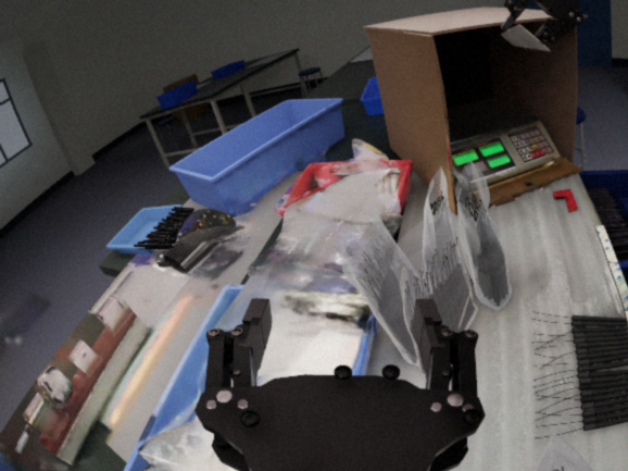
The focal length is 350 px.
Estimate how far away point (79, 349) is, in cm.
48.9
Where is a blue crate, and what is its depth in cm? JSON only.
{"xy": [273, 158], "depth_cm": 105.5}
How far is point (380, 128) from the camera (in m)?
1.313
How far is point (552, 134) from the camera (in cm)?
87.9
